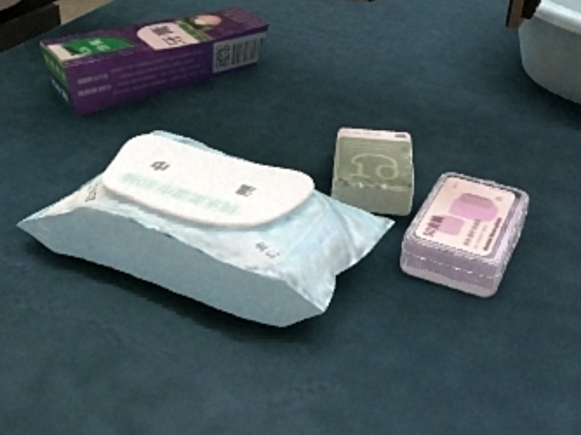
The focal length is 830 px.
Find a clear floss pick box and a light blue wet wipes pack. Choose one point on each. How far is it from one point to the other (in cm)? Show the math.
Clear floss pick box: pixel (460, 242), depth ≈ 46.9 cm
Light blue wet wipes pack: pixel (173, 209), depth ≈ 43.9 cm
Gap across the image ≈ 16.0 cm
Depth gap = 46.9 − 43.9 = 3.0 cm
Distance = √(gap across the image² + depth gap²) = √(16.0² + 3.0²) = 16.3 cm
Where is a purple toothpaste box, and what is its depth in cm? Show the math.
Position in the image: (84, 87)
Opposite edges: (50, 80), (264, 41)
Span in pixels = √((264 − 50)² + (80 − 41)²) = 218 px
Real span ≈ 18.2 cm
Depth = focal length × real span / span in pixels = 830 × 18.2 / 218 = 69.3 cm
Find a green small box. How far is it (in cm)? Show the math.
Position in the image: (371, 176)
Opposite edges: (334, 167), (413, 174)
Span in pixels = √((413 − 334)² + (174 − 167)²) = 79 px
Real span ≈ 5.1 cm
Depth = focal length × real span / span in pixels = 830 × 5.1 / 79 = 53.6 cm
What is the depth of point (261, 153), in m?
0.597
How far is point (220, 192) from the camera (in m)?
0.454
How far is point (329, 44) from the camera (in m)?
0.768
